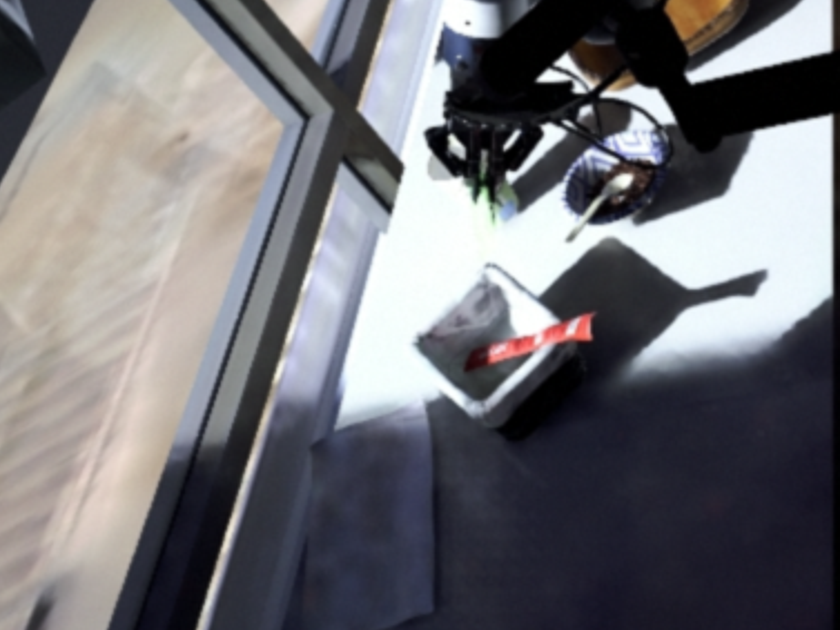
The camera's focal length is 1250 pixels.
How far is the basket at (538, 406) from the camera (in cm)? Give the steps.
True size ≈ 12.3 cm
Edge pixels: (504, 438), (583, 363)
Apparent size = √((583 - 504)² + (438 - 363)²) = 109 px
Distance from the camera = focal length · true size / apparent size = 1250 · 12.3 / 109 = 141.1 cm
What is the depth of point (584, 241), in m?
1.56
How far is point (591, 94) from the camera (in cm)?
116.8
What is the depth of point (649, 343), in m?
1.41
